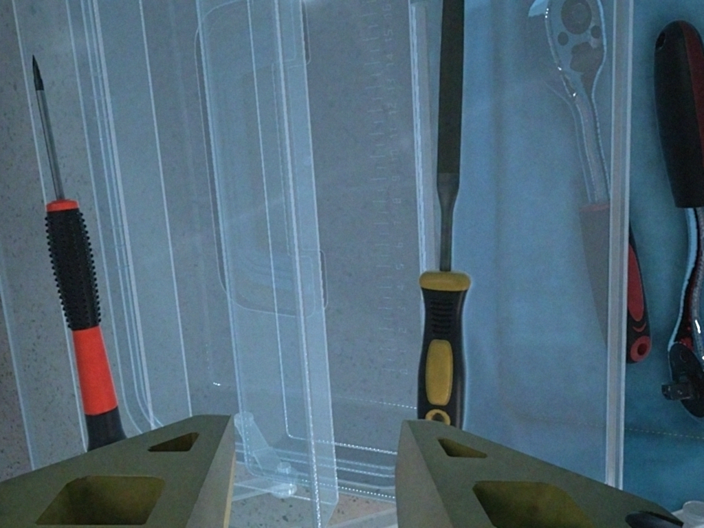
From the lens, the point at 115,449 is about 0.08 m away.
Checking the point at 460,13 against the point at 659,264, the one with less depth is the point at 460,13.
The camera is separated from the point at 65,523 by 0.07 m.
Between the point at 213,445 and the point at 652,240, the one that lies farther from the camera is the point at 652,240.
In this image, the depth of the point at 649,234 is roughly 0.25 m.
